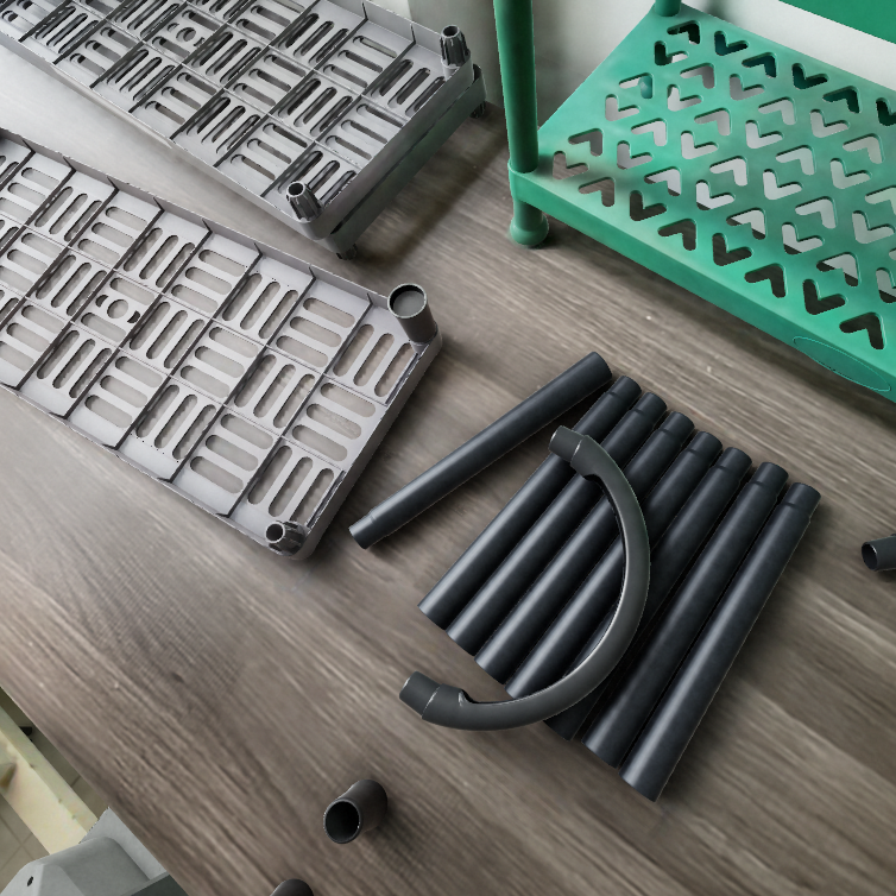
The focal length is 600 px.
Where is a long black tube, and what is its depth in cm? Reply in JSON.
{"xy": [595, 373], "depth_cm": 41.6}
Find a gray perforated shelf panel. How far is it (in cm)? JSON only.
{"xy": [119, 441], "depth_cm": 46.1}
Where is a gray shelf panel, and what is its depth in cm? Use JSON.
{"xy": [450, 57], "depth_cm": 47.2}
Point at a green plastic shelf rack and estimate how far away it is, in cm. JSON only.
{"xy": [530, 189], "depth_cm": 42.5}
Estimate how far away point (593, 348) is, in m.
0.448
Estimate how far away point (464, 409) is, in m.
0.444
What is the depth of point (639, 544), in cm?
35.5
